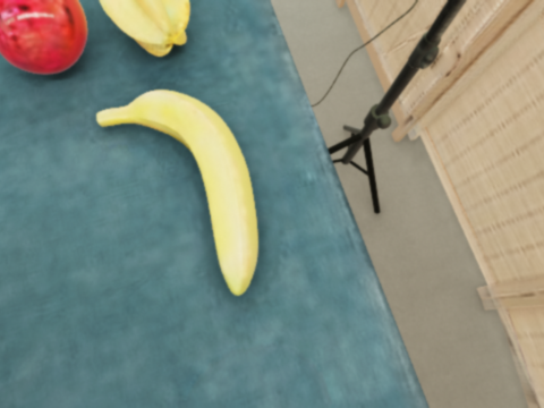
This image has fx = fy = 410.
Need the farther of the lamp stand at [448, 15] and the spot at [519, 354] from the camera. The spot at [519, 354]
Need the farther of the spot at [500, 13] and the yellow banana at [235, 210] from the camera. The spot at [500, 13]
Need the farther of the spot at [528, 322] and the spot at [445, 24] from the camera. The spot at [528, 322]
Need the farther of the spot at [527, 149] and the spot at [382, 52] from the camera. The spot at [382, 52]
